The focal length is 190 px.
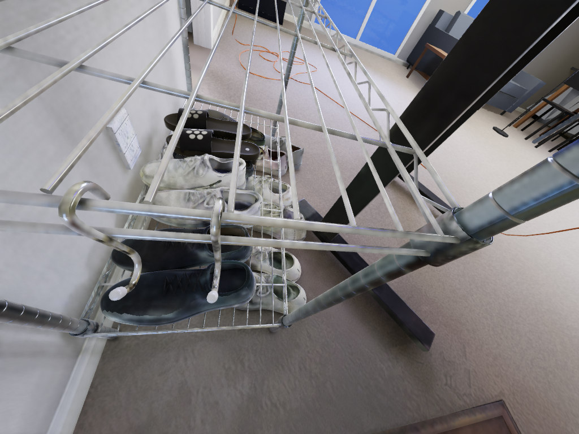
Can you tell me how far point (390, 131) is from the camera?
17.20 inches

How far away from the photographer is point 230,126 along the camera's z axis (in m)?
0.703

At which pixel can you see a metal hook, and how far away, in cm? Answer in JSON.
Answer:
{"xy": [68, 200], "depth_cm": 6.2}

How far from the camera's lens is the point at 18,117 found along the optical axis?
25.0cm

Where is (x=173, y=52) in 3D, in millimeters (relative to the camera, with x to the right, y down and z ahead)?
(-452, -640, 755)

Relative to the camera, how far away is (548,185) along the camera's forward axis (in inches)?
3.43

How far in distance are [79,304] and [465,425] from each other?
106.9 centimetres

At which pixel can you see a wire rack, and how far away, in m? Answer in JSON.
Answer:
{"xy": [456, 225], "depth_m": 0.117}

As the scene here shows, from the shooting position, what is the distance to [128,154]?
48.5 cm

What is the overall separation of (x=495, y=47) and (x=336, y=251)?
60.4 centimetres

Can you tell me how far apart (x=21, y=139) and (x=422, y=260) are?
0.483 m

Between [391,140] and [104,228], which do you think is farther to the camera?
[391,140]

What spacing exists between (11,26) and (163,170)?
1.250 feet

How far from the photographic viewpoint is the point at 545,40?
0.673 metres

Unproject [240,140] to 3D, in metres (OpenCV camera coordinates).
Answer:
(-0.028, -0.043, 0.108)

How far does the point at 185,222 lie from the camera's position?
19.48 inches

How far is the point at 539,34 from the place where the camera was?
0.260 metres

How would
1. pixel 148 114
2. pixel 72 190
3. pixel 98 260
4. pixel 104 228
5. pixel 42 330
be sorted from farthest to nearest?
pixel 148 114, pixel 98 260, pixel 42 330, pixel 104 228, pixel 72 190

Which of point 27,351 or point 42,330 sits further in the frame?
point 42,330
